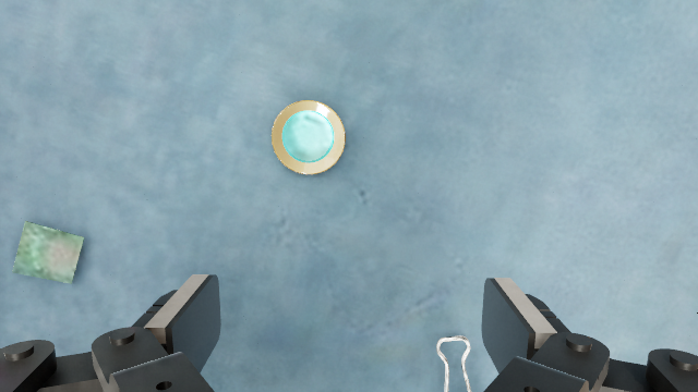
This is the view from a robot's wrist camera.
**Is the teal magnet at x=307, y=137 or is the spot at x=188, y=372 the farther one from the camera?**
teal magnet at x=307, y=137

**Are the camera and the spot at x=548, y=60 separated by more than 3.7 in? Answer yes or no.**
yes

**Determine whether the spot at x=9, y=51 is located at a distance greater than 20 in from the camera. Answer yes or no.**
no

